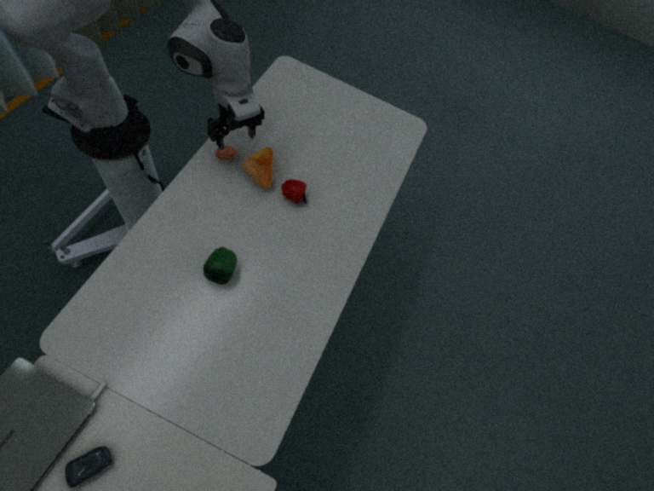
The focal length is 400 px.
Question: In this image, which is closer: the red bell pepper at (292, 189) or the dark grey small block at (99, 461)? Format: JSON
Answer: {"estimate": "dark grey small block"}

Question: Which of the orange triangular pastry at (262, 164) and the green bell pepper at (220, 262) is at the greater distance from the camera? Format: JSON
Answer: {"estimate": "orange triangular pastry"}

Question: Give me the range from the camera to pixel (9, 406). (Unit: millimetres) Format: JSON
Answer: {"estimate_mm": 826}

Question: What's the camera's distance to pixel (0, 19), in millimetres? Format: JSON
Answer: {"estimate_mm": 854}

